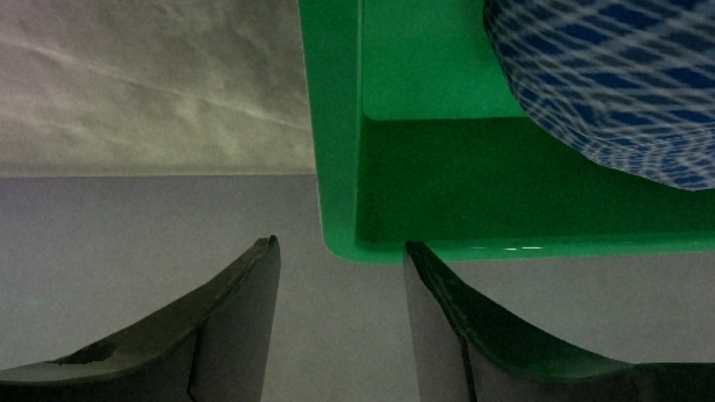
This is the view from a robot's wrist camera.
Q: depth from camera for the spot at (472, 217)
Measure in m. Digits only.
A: 0.181
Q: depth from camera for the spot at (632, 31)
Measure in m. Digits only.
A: 0.109
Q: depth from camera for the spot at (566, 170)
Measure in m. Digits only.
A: 0.190
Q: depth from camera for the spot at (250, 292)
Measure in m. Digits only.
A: 0.116
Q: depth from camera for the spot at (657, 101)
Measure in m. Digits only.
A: 0.116
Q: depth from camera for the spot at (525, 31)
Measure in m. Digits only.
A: 0.126
